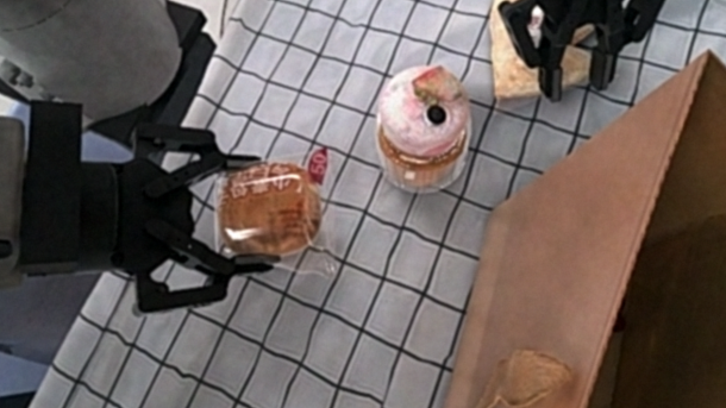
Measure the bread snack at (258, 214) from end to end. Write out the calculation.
Real size ≈ 9.4 cm
Edge pixels: (215, 216), (336, 213)
Apparent size = sqrt((336 - 215)^2 + (216 - 213)^2) = 121 px
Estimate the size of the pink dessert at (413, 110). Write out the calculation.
Real size ≈ 7.0 cm
Edge pixels: (378, 110), (470, 110)
Apparent size = 470 - 378 = 92 px
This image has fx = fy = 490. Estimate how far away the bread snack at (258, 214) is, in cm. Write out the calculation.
Depth = focal length * real size / apparent size = 490 * 9.4 / 121 = 38.1 cm
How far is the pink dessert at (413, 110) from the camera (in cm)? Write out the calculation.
Depth = focal length * real size / apparent size = 490 * 7.0 / 92 = 37.3 cm
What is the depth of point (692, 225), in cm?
32.8
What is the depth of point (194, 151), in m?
0.391
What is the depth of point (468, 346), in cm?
37.6
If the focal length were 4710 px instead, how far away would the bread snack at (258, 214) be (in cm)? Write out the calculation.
Depth = focal length * real size / apparent size = 4710 * 9.4 / 121 = 365.9 cm
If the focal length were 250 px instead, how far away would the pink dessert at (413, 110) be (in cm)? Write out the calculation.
Depth = focal length * real size / apparent size = 250 * 7.0 / 92 = 19.0 cm
